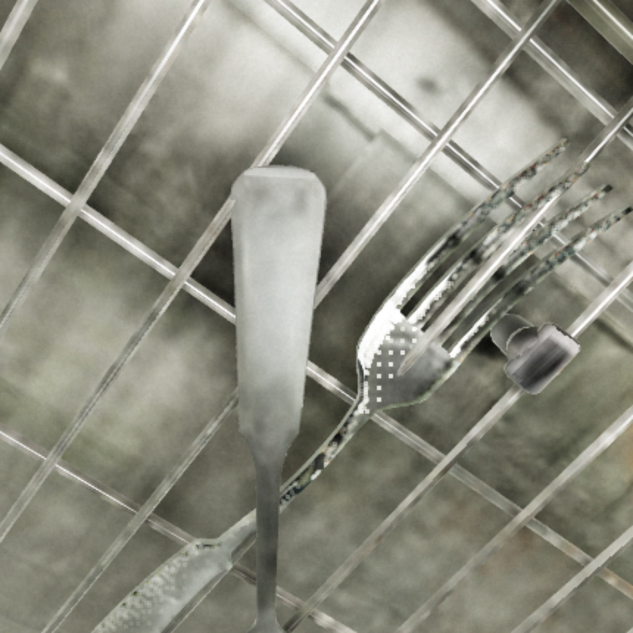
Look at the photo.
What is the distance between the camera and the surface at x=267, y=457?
The distance between the lens and the surface at x=267, y=457 is 11.4 cm.
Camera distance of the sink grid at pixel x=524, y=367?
The scene depth at the sink grid at pixel x=524, y=367 is 12.0 cm.
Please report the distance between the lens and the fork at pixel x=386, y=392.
The fork at pixel x=386, y=392 is at a depth of 11.9 cm.
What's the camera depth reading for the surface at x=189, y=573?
In this image, the depth of the surface at x=189, y=573 is roughly 13.5 cm.
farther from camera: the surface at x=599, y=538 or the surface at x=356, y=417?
Of the surface at x=599, y=538 and the surface at x=356, y=417, the one sitting further away is the surface at x=599, y=538.
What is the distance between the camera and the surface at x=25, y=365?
The surface at x=25, y=365 has a depth from the camera of 14.1 cm.
